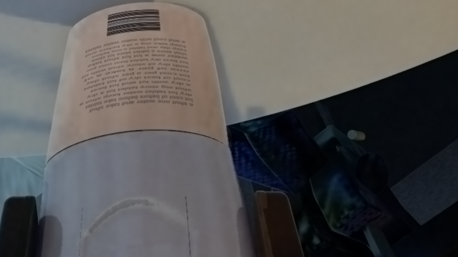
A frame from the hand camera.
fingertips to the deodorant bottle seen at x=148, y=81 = 3.9 centimetres
